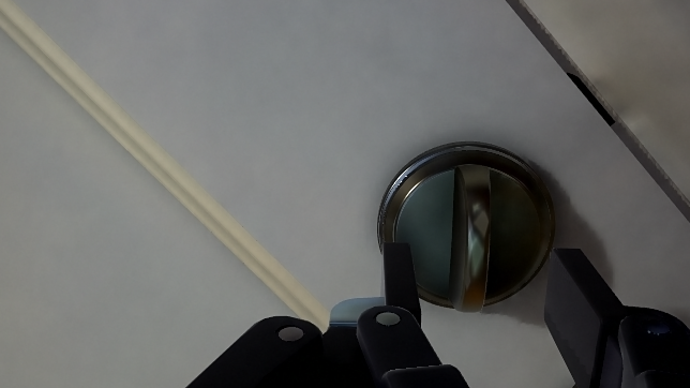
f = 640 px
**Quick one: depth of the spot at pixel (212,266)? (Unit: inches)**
10.2 inches

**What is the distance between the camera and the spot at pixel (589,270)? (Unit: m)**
0.151 meters

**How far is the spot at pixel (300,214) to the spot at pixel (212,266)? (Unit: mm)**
47 millimeters

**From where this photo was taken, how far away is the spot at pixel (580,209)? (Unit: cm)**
23.2 centimeters

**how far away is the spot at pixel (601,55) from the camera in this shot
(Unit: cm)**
21.1 centimeters

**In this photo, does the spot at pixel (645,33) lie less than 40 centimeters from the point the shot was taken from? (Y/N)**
Y

